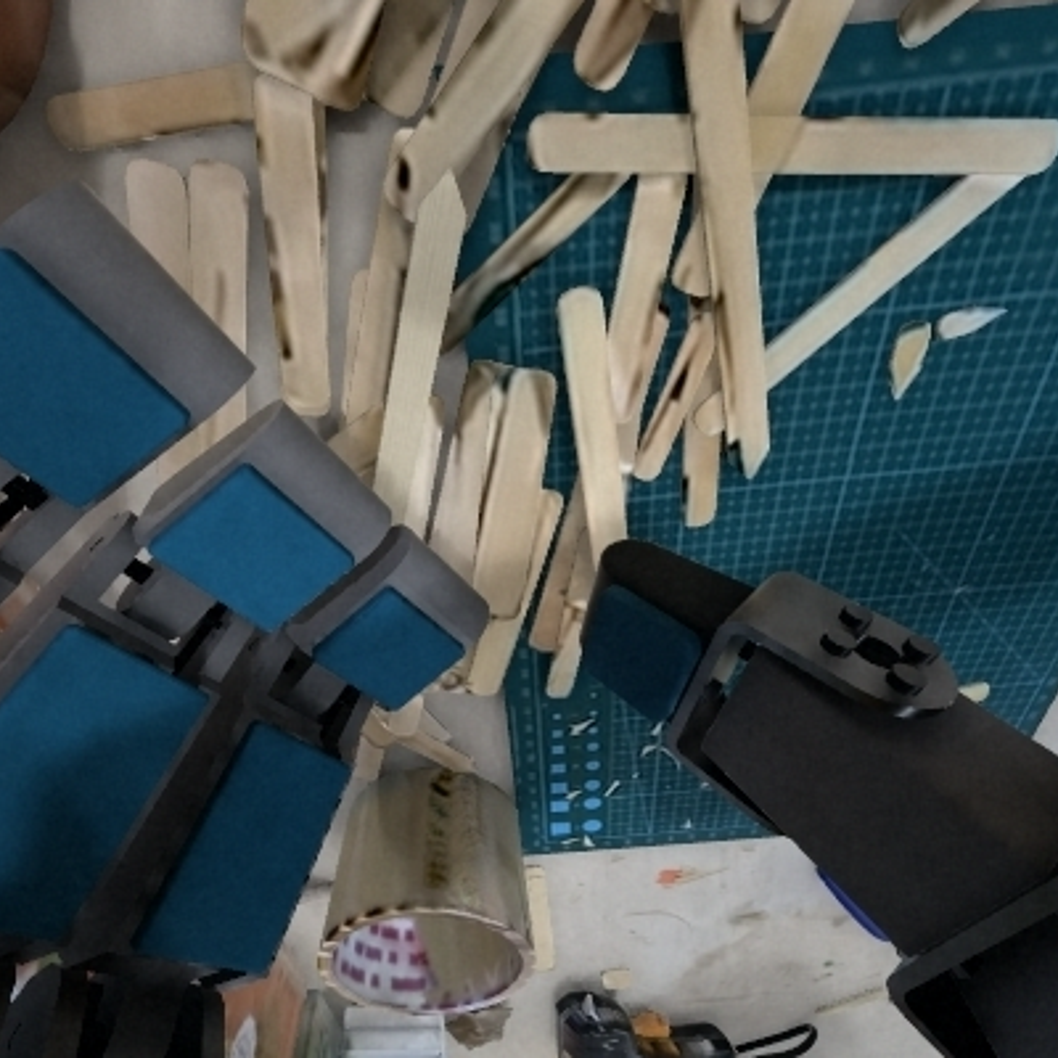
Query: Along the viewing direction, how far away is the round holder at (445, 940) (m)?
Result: Roughly 0.237m.
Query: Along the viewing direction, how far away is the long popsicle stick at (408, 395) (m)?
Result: Roughly 0.142m.
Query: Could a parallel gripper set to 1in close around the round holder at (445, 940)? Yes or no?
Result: no
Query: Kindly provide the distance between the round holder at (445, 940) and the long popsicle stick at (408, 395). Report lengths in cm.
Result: Roughly 24.5cm in a straight line.
